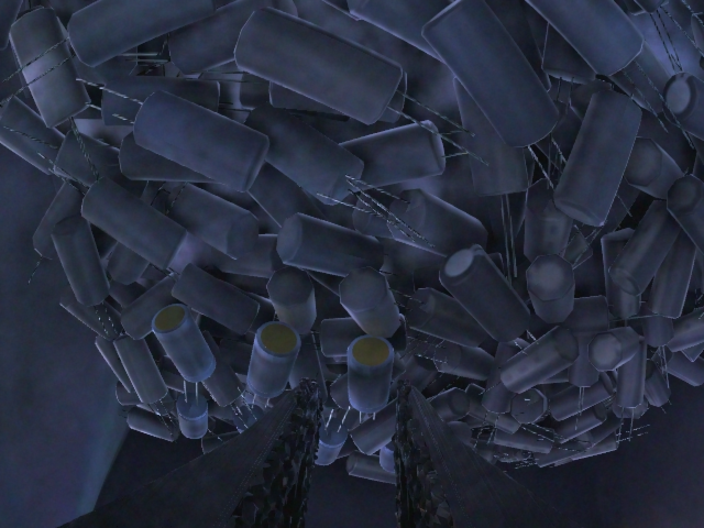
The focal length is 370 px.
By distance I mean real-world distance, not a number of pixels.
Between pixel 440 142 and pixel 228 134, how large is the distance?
0.152 ft

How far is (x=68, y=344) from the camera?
11.6 centimetres

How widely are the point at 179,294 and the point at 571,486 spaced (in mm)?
227

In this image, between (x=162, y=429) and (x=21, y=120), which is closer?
(x=21, y=120)

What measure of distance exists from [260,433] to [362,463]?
4.34 inches

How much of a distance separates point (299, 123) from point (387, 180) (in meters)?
0.024

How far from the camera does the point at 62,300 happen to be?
0.322 ft

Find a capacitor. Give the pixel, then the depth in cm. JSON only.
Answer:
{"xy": [174, 140], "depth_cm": 6.1}

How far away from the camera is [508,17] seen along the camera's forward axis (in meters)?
0.061

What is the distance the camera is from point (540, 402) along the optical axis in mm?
104

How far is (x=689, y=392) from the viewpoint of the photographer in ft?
0.372

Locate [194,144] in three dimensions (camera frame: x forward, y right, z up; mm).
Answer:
(61, -29, 22)

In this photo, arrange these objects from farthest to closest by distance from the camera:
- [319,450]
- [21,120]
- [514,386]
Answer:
[319,450] → [514,386] → [21,120]

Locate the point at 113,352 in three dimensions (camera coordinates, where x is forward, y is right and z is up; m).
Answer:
(0.125, -0.097, -0.036)

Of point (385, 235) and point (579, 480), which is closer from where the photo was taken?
point (385, 235)

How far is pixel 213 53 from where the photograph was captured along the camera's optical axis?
0.205ft

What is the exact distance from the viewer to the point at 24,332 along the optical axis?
90 mm

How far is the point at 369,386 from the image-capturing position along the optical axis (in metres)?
0.101
